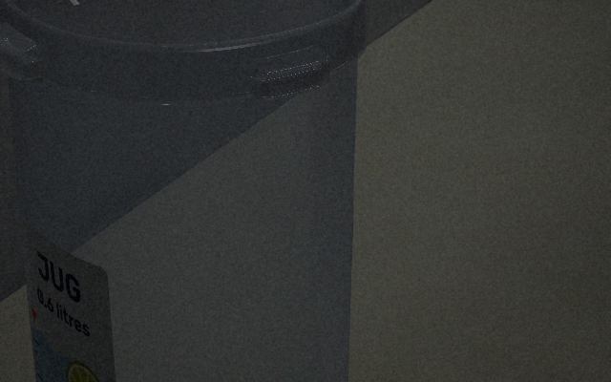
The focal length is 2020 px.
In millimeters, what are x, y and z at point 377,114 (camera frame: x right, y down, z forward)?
(30, -32, 843)

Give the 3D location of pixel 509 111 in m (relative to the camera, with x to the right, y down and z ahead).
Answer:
(0.085, -0.033, 0.846)

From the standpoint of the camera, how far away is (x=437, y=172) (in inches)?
30.95

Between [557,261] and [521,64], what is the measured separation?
20.2 centimetres

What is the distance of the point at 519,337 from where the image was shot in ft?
2.17

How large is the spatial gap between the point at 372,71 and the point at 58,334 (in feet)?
1.49

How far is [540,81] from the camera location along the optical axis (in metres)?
0.88

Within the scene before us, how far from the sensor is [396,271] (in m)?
0.70

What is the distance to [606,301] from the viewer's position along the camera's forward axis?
2.247 feet

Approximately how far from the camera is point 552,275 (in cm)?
70.3

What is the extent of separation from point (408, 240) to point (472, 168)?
72 mm

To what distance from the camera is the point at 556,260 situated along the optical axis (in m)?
0.71

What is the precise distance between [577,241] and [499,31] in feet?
0.75

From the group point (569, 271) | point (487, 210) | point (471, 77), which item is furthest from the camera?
point (471, 77)

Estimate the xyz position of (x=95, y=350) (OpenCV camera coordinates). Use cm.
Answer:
(-4.6, 3.5, 44.1)

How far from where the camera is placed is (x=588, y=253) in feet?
2.36

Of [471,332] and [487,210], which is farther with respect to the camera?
[487,210]

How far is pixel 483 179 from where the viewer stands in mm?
780

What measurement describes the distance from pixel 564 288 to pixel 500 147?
0.13 metres

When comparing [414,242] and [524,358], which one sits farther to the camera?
[414,242]

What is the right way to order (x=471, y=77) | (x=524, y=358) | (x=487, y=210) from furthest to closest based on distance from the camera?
(x=471, y=77), (x=487, y=210), (x=524, y=358)

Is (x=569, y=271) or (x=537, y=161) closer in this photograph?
(x=569, y=271)

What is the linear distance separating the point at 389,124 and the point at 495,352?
0.655ft
